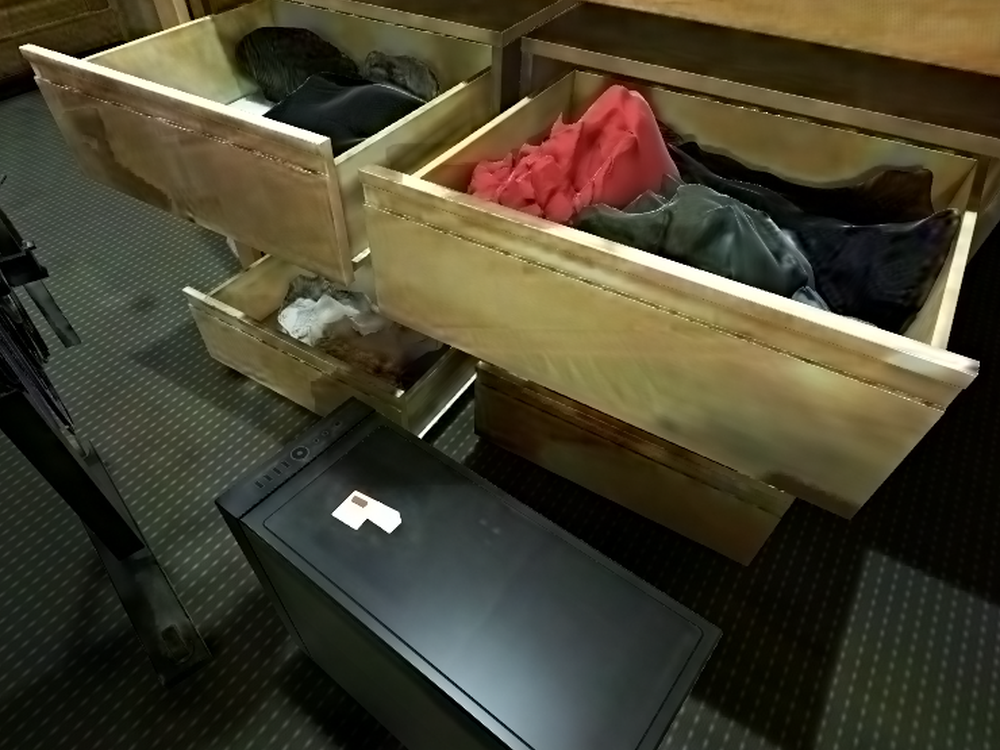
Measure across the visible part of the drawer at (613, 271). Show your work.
Real size ~ 60.3 cm
Edge pixels: (365, 216), (946, 345)
Size in the image = sqrt((946 - 365)**2 + (345 - 216)**2) = 595 px
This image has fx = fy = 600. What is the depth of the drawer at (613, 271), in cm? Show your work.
Distance = focal length * real size / size in the image = 600 * 60.3 / 595 = 60.8 cm
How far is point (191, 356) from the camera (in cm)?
156.9
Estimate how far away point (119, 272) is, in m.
1.809
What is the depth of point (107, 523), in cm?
106.3
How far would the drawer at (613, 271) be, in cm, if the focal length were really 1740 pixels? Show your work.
Distance = focal length * real size / size in the image = 1740 * 60.3 / 595 = 176.3 cm
